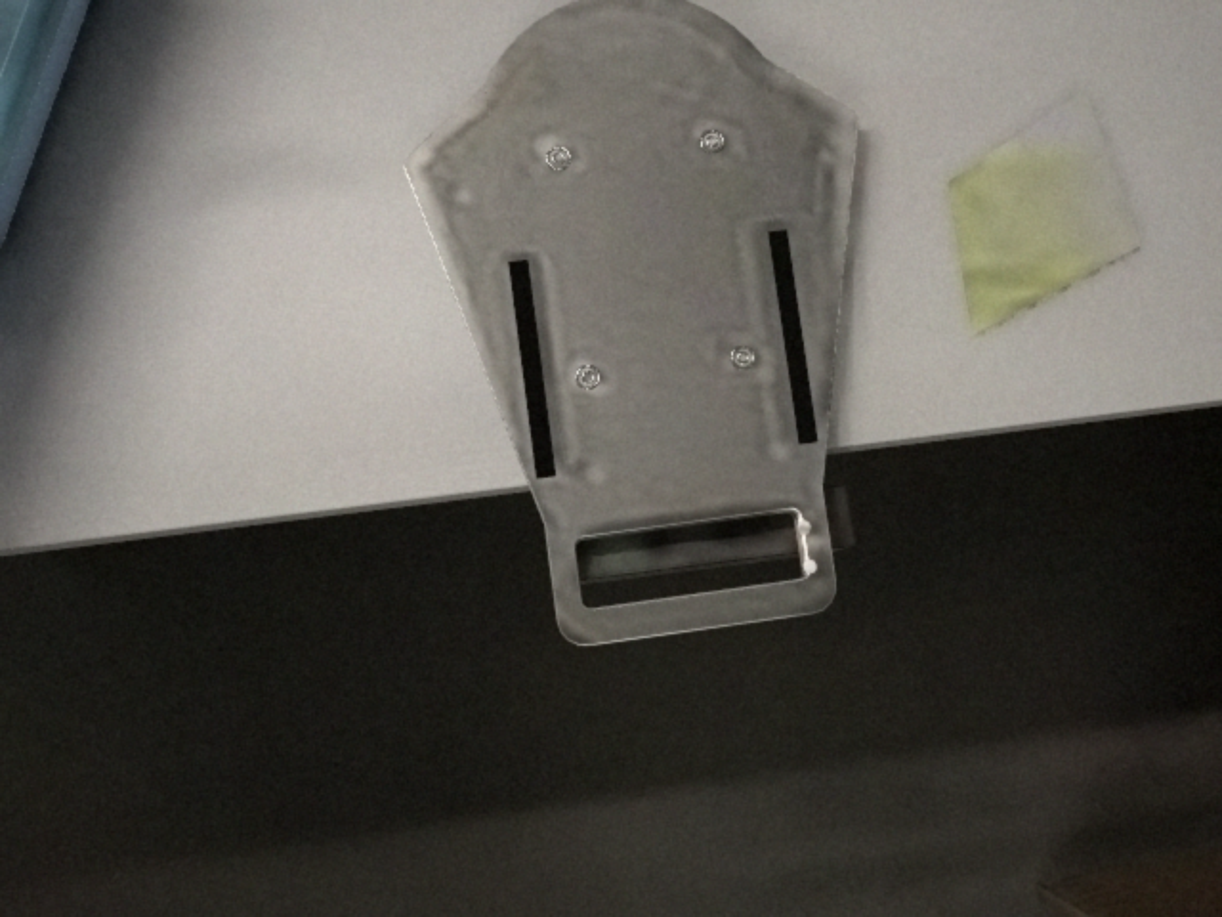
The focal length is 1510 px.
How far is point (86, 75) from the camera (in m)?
0.662
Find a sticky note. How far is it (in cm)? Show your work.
Location: (1066, 211)
Edge pixels: (958, 250), (1112, 168)
Apparent span = √((1112 - 958)² + (250 - 168)²) = 174 px
Actual span ≈ 8.3 cm
Distance from the camera = focal length × actual span / apparent span = 1510 × 8.3 / 174 = 72.0 cm
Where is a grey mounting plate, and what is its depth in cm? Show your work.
Location: (554, 222)
Edge pixels: (464, 322), (838, 322)
Apparent span = 838 - 464 = 374 px
Actual span ≈ 16.1 cm
Distance from the camera = focal length × actual span / apparent span = 1510 × 16.1 / 374 = 65.0 cm
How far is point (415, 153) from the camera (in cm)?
65.0
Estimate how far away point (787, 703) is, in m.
1.312
